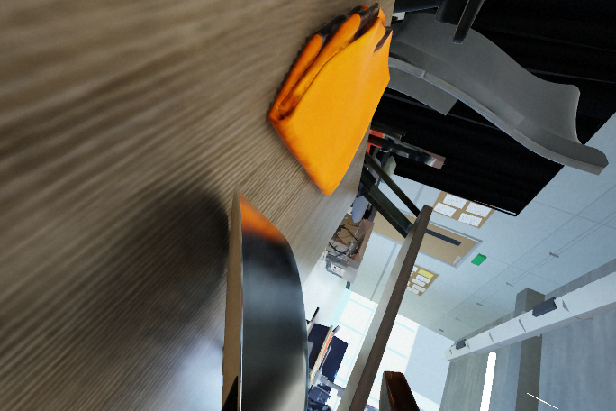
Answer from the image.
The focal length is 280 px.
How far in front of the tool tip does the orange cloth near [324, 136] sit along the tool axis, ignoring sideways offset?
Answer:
14.1 cm
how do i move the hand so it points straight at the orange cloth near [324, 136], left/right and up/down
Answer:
Right: 0.2 cm; up: 10.5 cm
